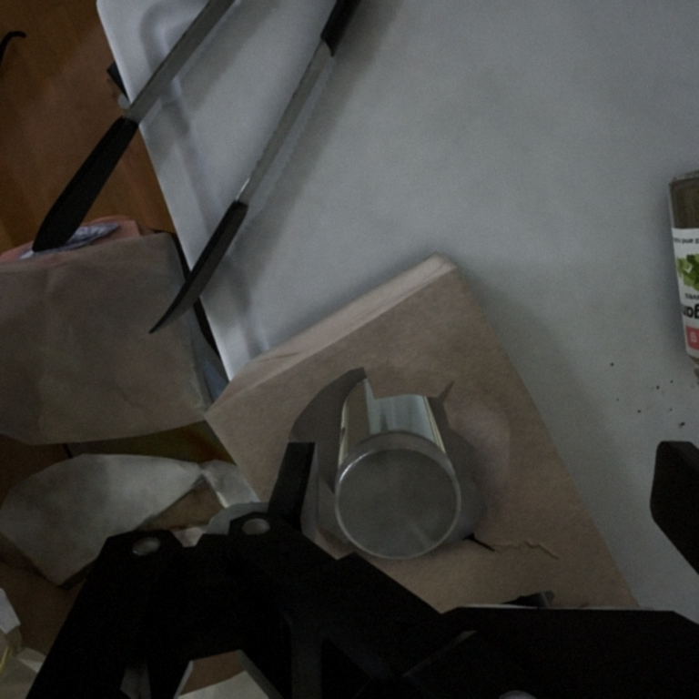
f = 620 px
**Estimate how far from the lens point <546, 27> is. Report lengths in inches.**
11 in from the camera.

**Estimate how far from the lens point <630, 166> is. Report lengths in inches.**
11 in from the camera.

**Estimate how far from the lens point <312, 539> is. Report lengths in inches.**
6 in from the camera.

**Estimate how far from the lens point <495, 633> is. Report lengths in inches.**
4 in from the camera.

